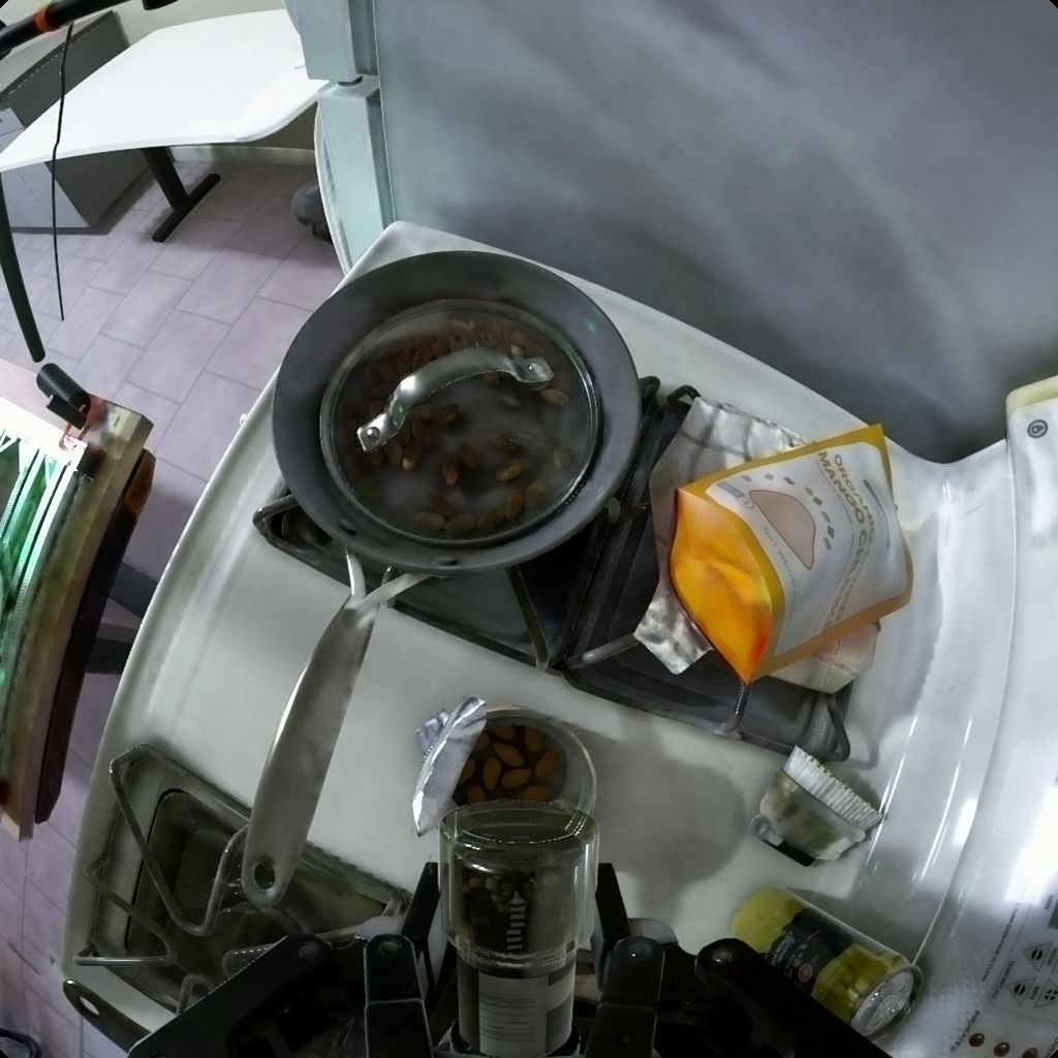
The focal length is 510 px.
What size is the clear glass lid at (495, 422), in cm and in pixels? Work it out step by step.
Physical size ≈ 16.8 cm
Edge pixels: (320, 422), (598, 422)
Size in pixels = 598 − 320 = 278 px
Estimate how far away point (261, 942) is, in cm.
22.7
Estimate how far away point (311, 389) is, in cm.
28.3
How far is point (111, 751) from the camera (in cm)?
25.0
